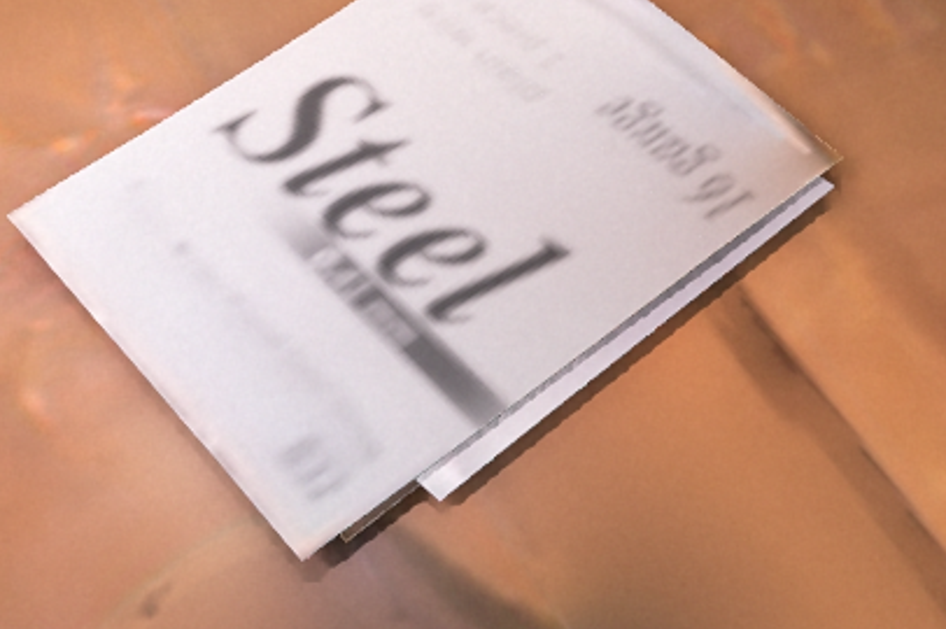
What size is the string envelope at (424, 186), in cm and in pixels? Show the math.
Real size ≈ 14.5 cm
Edges: (155, 388), (661, 9)
Size in pixels = √((661 - 155)² + (388 - 9)²) = 632 px
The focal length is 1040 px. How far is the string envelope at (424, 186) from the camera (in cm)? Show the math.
Depth = focal length · real size / size in pixels = 1040 · 14.5 / 632 = 23.9 cm
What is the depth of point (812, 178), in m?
0.219
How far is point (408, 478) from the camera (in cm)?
19.9
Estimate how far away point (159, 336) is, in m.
0.216
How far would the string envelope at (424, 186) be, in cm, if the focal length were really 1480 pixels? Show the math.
Depth = focal length · real size / size in pixels = 1480 · 14.5 / 632 = 34.0 cm
